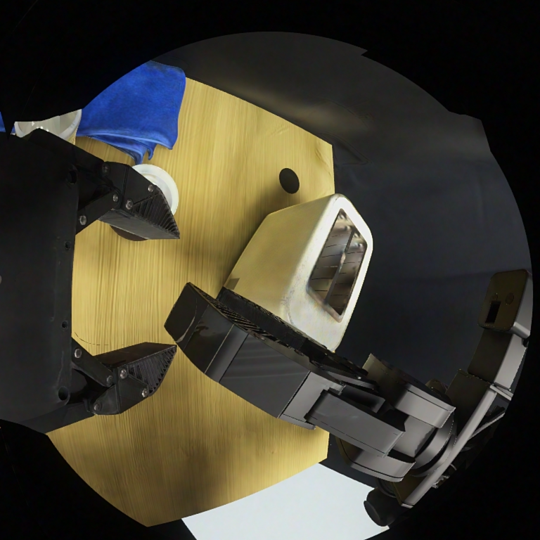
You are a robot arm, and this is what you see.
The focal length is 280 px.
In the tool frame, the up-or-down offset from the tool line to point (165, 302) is 14 mm down.
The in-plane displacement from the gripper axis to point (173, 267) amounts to 91 mm left and 38 mm up.
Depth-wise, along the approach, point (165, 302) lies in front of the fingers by 183 mm.
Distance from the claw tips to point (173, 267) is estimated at 214 mm.
